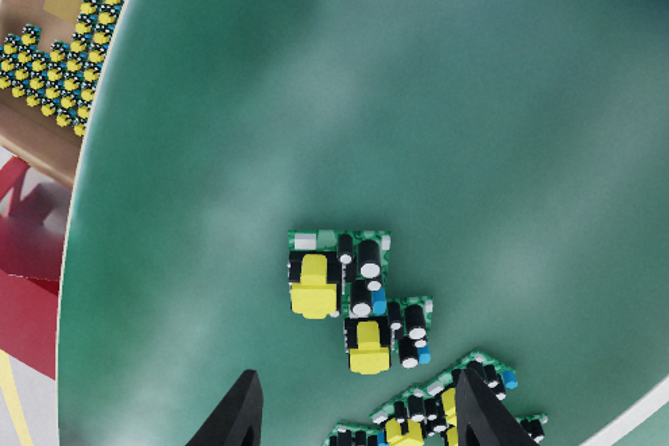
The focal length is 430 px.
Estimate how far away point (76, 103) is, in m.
0.562
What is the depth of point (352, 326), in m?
0.158
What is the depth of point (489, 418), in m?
0.081
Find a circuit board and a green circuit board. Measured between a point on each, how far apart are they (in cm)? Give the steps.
Circuit board: at (414, 325), depth: about 15.1 cm
Green circuit board: at (361, 268), depth: about 13.6 cm
Gap across the image: about 3.2 cm
Depth gap = 15.1 - 13.6 = 1.5 cm
Total distance = sqrt(gap across the image^2 + depth gap^2) = sqrt(3.2^2 + 1.5^2) = 3.5 cm
